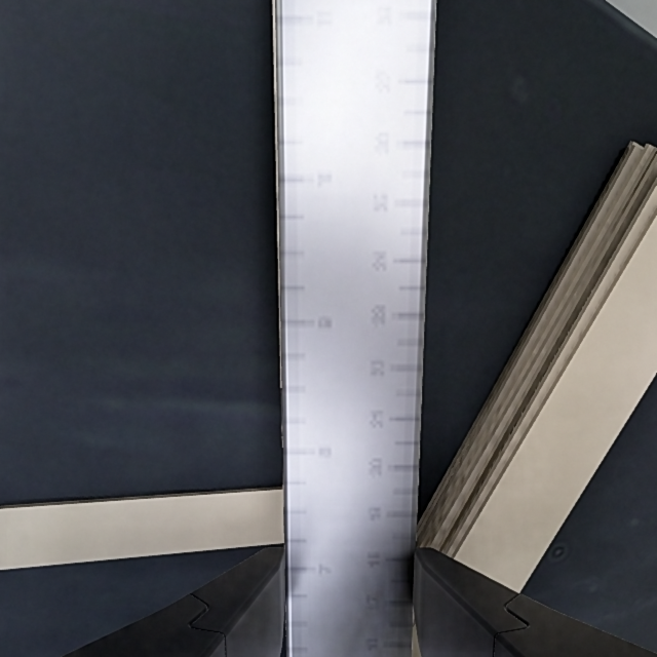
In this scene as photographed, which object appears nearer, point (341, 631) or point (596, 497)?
point (341, 631)

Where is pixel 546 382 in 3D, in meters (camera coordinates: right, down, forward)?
(0.052, 0.013, 0.178)

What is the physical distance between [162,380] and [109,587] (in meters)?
0.057

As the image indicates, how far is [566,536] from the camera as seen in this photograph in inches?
8.90

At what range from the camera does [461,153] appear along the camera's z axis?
167 mm

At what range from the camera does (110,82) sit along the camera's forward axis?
13.9 centimetres

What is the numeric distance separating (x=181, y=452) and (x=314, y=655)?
0.176 ft

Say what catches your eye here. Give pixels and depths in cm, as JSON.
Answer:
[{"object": "narrow beige cardboard offcut", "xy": [171, 512], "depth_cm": 17.7}, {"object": "silver metal ruler", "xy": [365, 584], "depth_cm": 15.0}, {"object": "cardboard strip", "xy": [608, 253], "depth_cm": 17.4}]

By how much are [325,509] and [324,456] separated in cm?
1.1

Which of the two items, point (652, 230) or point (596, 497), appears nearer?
point (652, 230)

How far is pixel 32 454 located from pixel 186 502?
3.7 centimetres

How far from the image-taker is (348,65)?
4.83 inches

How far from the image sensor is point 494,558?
0.631 ft

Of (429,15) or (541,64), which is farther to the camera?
(541,64)

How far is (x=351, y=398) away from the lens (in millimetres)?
139

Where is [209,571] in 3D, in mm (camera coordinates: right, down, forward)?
(-30, 62, 189)

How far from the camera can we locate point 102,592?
18.2 cm

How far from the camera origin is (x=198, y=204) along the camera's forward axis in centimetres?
15.3
